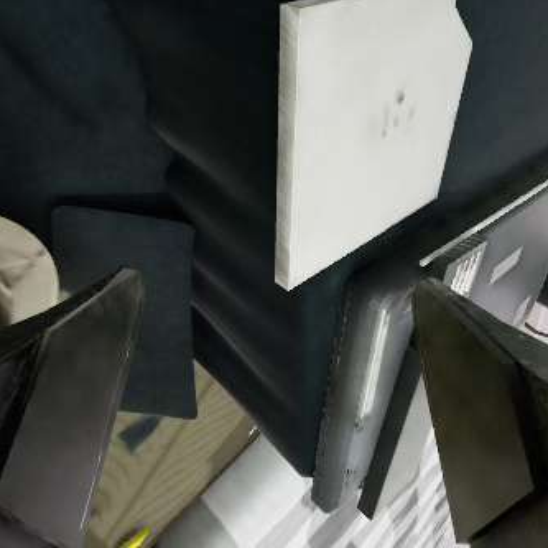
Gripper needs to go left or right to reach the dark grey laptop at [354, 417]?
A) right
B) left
A)
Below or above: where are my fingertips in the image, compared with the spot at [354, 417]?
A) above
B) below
A)
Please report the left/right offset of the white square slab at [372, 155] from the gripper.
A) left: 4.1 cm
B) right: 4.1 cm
B)
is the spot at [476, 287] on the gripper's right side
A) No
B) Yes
B)
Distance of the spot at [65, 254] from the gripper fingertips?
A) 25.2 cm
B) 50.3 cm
A)
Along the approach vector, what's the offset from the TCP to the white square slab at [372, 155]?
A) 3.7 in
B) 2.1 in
A)
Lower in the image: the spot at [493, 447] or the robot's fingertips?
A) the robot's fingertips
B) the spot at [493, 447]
B)
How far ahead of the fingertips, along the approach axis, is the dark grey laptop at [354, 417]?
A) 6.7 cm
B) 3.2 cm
B)
